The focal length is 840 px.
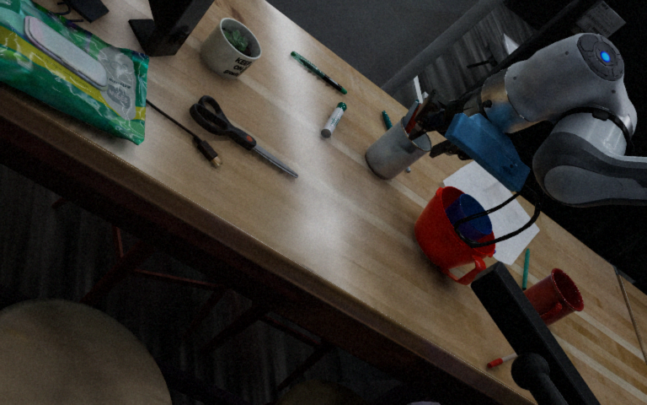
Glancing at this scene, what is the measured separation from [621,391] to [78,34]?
4.029 ft

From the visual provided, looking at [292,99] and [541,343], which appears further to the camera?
[292,99]

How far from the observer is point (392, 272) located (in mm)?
1309

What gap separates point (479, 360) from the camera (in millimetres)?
1343

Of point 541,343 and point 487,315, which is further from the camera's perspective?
point 487,315

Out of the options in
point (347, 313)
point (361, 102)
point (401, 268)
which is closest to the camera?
point (347, 313)

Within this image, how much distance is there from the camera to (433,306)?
133.8cm

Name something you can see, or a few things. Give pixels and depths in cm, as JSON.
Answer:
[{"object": "green wipes pack", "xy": [82, 80], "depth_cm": 99.8}, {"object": "white plant pot", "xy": [226, 60], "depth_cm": 125.9}]

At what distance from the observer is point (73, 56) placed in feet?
3.310

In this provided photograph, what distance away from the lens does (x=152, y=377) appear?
50.45 inches

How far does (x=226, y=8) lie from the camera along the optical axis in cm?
142.0

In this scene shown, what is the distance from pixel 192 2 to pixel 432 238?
54.7 cm

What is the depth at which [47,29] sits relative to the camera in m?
1.001

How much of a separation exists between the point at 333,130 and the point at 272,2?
136.3 cm

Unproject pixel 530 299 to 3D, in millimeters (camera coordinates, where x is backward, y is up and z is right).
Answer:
(-1550, -179, 384)

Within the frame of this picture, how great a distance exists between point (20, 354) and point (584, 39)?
2.809 ft

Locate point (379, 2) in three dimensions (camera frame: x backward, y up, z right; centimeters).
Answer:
(-249.6, 59.5, 16.7)

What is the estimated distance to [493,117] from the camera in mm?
1153
